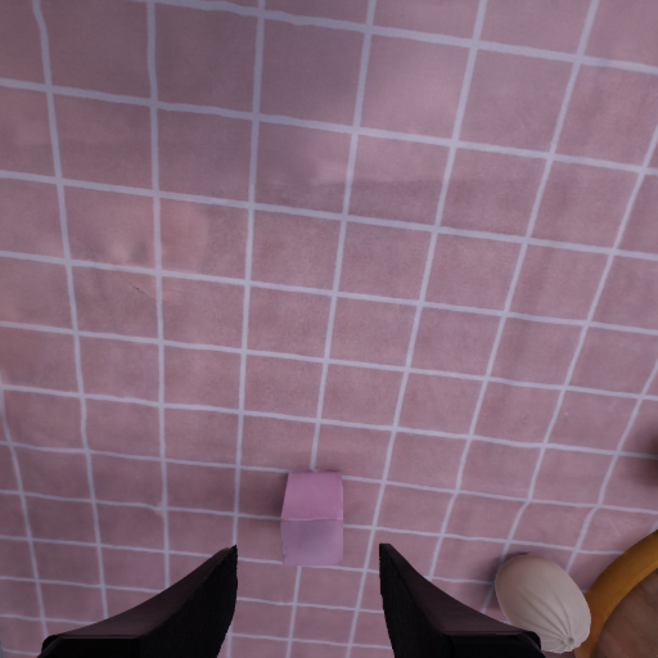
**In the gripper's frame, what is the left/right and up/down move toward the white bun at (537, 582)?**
140 mm right and 46 mm down.

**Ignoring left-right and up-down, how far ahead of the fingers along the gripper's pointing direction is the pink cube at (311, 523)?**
28 mm forward.

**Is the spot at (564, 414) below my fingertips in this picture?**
No.

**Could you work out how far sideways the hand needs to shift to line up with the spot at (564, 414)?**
Approximately 152 mm right.

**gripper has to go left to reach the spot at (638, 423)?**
No

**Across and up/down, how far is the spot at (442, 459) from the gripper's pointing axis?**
It's 81 mm right and 30 mm up in the gripper's frame.

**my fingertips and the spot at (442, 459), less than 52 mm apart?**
No

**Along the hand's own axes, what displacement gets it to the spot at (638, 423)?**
The hand-frame displacement from the fingertips to the spot at (638, 423) is 197 mm right, 54 mm up and 45 mm forward.

